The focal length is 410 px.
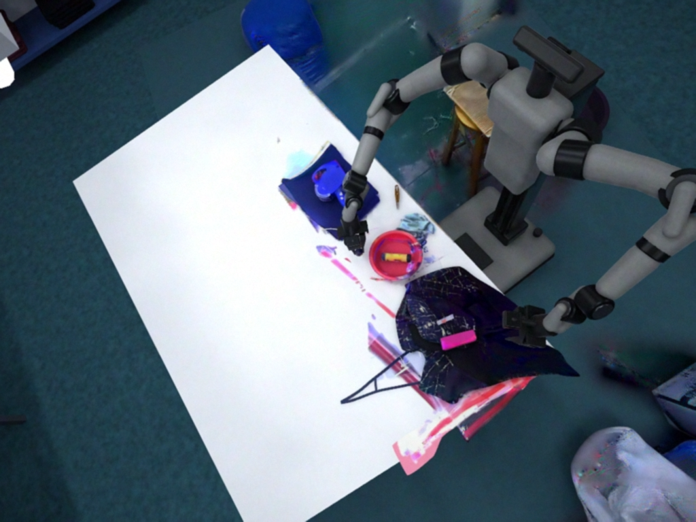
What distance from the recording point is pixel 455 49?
1.05 m

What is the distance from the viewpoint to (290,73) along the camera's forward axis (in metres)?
1.84

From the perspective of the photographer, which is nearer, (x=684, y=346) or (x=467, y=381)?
(x=467, y=381)

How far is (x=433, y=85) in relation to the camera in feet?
3.70

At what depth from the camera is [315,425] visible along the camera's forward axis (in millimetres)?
1329

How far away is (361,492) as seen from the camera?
193.0 centimetres

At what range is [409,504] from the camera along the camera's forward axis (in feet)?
6.17

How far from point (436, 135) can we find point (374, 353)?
1614mm

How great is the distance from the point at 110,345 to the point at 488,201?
2285mm

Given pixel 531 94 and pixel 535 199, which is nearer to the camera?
pixel 531 94

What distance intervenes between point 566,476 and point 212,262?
177.8 centimetres

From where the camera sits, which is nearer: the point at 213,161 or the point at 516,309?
the point at 516,309

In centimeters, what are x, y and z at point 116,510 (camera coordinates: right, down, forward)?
(-118.5, 127.9, 210.0)

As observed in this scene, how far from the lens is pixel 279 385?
139.1 cm

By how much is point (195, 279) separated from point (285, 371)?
0.52 m

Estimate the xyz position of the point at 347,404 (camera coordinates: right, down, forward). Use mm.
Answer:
(-1, 467, 1332)

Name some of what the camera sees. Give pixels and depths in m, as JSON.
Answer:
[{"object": "pink rectangular block", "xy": [452, 342], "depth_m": 1.299}, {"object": "dark fabric garment", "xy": [448, 290], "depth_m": 1.383}, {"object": "wooden stool", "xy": [463, 120], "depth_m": 1.842}, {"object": "red plastic basin", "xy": [393, 242], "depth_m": 1.482}, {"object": "light blue rag", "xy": [414, 221], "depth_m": 1.480}]

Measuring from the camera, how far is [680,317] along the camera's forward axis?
1.94 meters
